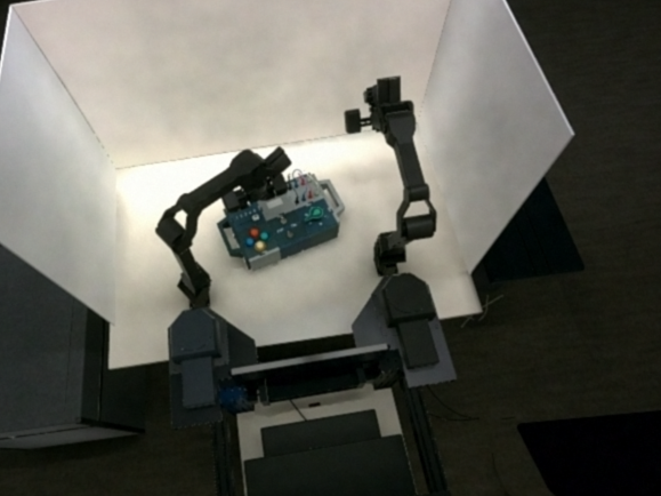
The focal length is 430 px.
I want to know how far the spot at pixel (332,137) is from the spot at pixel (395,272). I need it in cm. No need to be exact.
57 centimeters

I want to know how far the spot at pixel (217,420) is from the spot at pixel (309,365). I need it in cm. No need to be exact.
28 centimeters

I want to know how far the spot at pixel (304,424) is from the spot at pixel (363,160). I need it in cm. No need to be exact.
92 centimeters

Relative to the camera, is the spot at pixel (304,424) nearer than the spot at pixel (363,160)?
Yes

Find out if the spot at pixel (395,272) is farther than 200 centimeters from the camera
No

